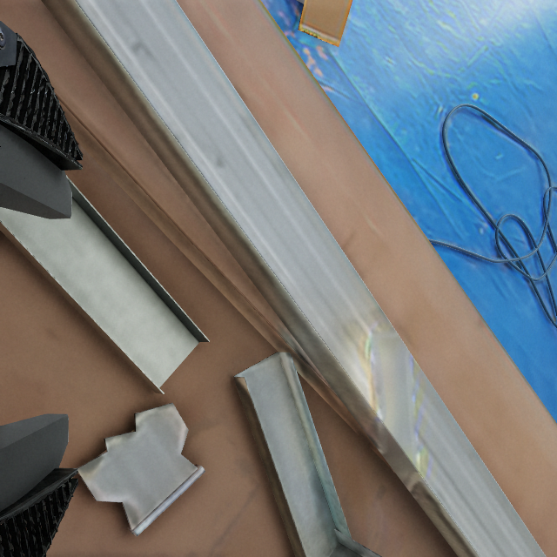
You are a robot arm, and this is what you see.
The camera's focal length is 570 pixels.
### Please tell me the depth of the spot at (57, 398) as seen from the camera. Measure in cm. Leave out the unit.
25.9

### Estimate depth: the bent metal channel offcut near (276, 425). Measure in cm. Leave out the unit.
32.8

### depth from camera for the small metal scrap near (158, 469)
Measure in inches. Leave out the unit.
10.9

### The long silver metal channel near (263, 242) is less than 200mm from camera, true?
No.

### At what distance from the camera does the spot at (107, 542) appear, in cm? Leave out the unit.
26.6

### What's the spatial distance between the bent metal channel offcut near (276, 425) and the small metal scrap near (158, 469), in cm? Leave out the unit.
7.6

